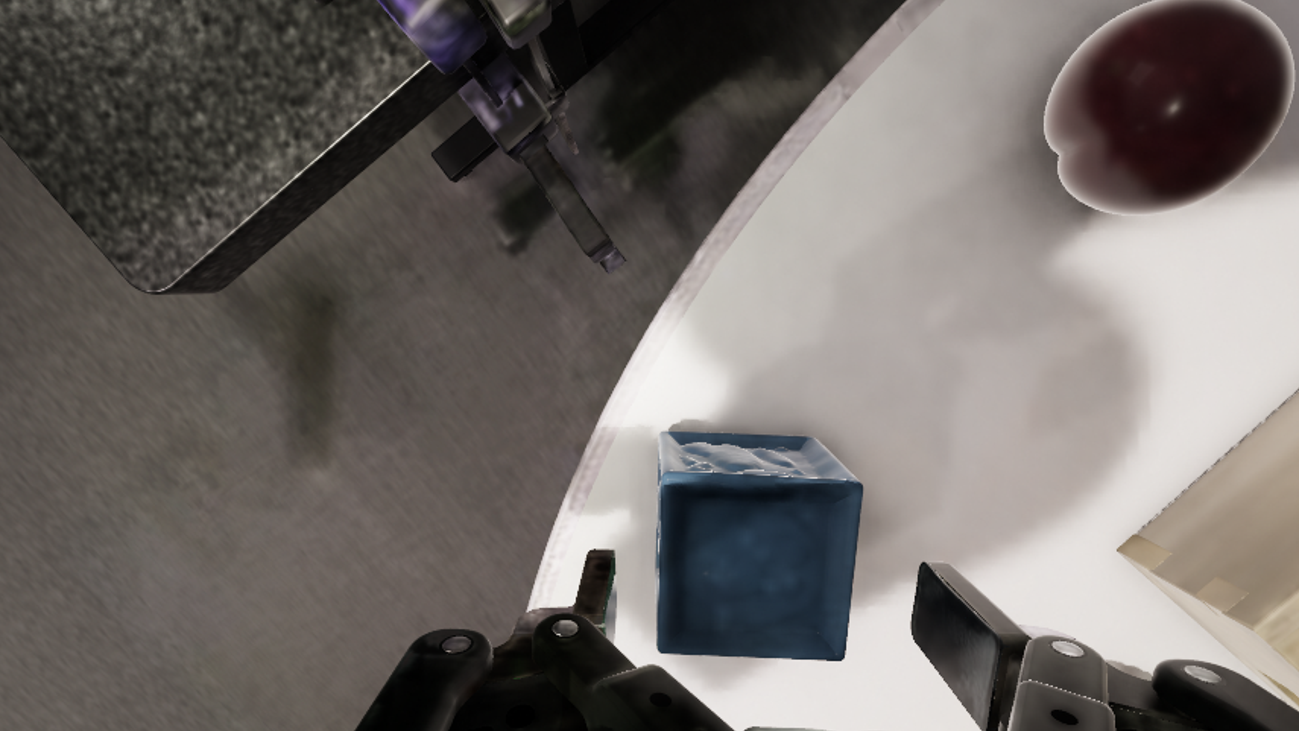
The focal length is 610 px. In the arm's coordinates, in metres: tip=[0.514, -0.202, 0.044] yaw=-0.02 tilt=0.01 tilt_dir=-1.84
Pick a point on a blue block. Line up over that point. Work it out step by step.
Blue block: pixel (771, 585)
Spot straight below the gripper: (752, 563)
Offset right in the picture ≈ 0.005 m
Offset up in the picture ≈ -0.007 m
Picture right, in the arm's axes = (cos(yaw), sin(yaw)) = (cos(-0.02), sin(-0.02)) = (1.000, -0.020)
Picture up, in the arm's axes = (-sin(yaw), cos(yaw)) = (0.020, 1.000)
Move = offset right * picture right + offset up * picture up = 0.005 * (1.000, -0.020) + (-0.007) * (0.020, 1.000) = (0.005, -0.007) m
New position = tip + move = (0.514, -0.202) + (0.005, -0.007) = (0.519, -0.209) m
Distance to move = sqrt(0.005^2 + (-0.007)^2) = 0.009 m
Lined up already (within 0.02 m)? 0.009 < 0.02, so yes
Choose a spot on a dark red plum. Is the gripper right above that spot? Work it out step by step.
Dark red plum: pixel (1129, 111)
Spot straight below the gripper: (752, 563)
Offset right in the picture ≈ 0.083 m
Offset up in the picture ≈ 0.119 m
Picture right, in the arm's axes = (cos(yaw), sin(yaw)) = (cos(-0.02), sin(-0.02)) = (1.000, -0.020)
Picture up, in the arm's axes = (-sin(yaw), cos(yaw)) = (0.020, 1.000)
Move = offset right * picture right + offset up * picture up = 0.083 * (1.000, -0.020) + 0.119 * (0.020, 1.000) = (0.085, 0.117) m
New position = tip + move = (0.514, -0.202) + (0.085, 0.117) = (0.599, -0.085) m
Distance to move = sqrt(0.085^2 + 0.117^2) = 0.145 m
Lined up (within 0.02 m)? 0.145 >= 0.02, so no
